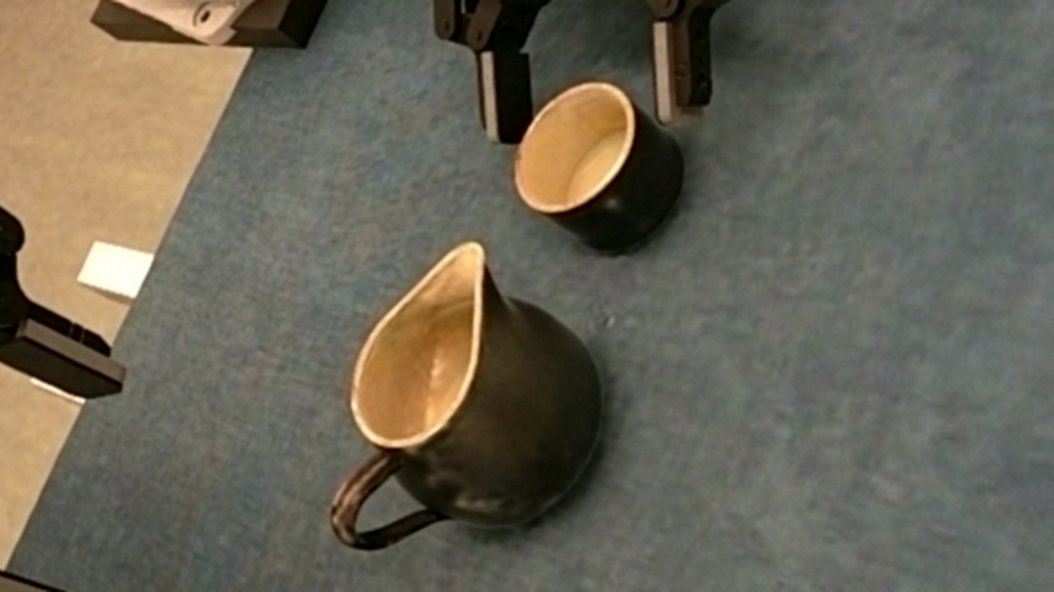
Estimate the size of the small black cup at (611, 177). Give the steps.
Actual span ≈ 6.7 cm
Edge pixels: (536, 117), (664, 219)
Apparent span = √((664 - 536)² + (219 - 117)²) = 164 px
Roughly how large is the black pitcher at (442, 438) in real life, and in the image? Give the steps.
Actual span ≈ 11.6 cm
Edge pixels: (340, 541), (560, 321)
Apparent span = √((560 - 340)² + (541 - 321)²) = 311 px
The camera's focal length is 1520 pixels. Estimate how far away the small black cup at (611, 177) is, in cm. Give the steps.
Depth = focal length · actual span / apparent span = 1520 · 6.7 / 164 = 62.1 cm
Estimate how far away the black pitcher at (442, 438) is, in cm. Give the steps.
Depth = focal length · actual span / apparent span = 1520 · 11.6 / 311 = 56.7 cm
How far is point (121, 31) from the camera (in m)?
0.947
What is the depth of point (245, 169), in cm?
81.4
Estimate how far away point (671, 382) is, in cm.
56.8
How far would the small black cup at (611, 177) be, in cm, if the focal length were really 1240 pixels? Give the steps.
Depth = focal length · actual span / apparent span = 1240 · 6.7 / 164 = 50.7 cm
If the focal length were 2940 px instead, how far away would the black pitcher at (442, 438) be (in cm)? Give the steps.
Depth = focal length · actual span / apparent span = 2940 · 11.6 / 311 = 109.7 cm
